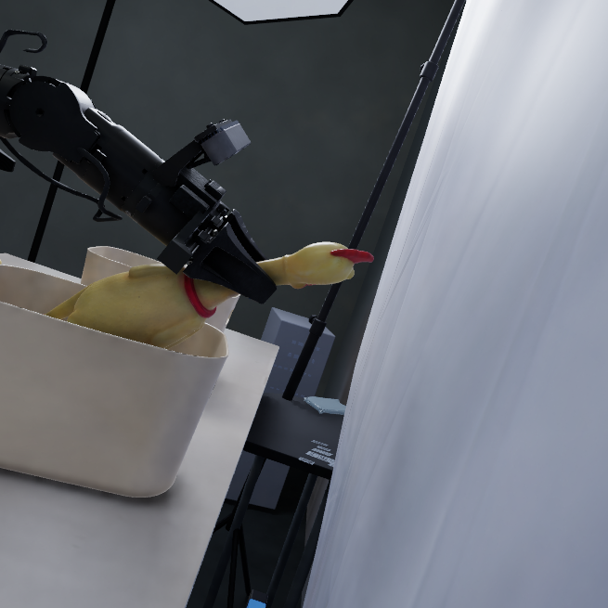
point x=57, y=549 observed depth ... 458 mm
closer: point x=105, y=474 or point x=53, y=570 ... Point x=53, y=570
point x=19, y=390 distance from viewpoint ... 515 mm
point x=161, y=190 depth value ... 505 mm
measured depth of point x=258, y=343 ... 1447 mm
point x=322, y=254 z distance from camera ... 517 mm
